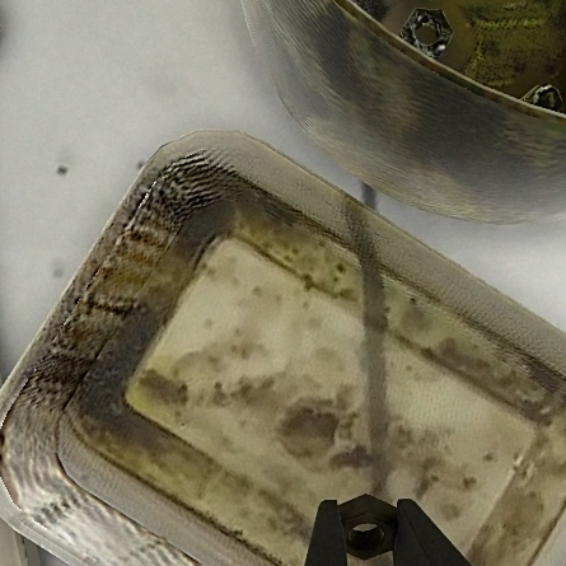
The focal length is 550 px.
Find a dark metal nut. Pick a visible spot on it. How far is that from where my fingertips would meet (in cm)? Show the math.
Where the fingertips would meet: at (364, 519), depth ≈ 11.5 cm
Dark metal nut: at (374, 545), depth ≈ 11.4 cm
Ahead = object depth - fingertip depth = 11.4 - 11.5 = -0.1 cm
Right of the fingertips ≈ 0.2 cm
Down from the fingertips ≈ 0.5 cm
Distance = √(ahead² + right² + down²) = √((-0.1)² + 0.2² + 0.5²) = 0.5 cm
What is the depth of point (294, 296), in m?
0.167
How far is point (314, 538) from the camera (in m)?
0.095
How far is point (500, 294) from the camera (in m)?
0.147
